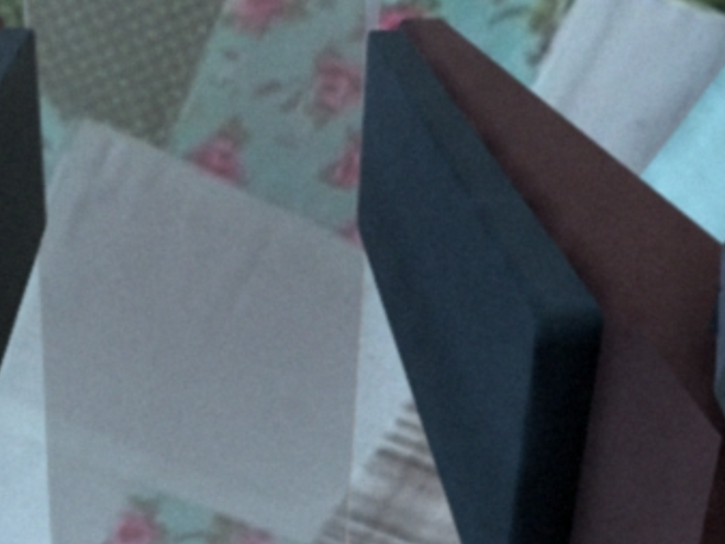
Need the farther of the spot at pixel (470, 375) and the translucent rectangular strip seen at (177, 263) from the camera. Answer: The translucent rectangular strip seen at (177, 263)
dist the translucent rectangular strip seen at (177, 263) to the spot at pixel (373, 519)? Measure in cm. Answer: Around 21.6cm
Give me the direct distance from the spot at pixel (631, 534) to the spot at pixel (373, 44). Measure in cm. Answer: Around 6.2cm
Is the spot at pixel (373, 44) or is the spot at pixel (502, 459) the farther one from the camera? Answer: The spot at pixel (373, 44)
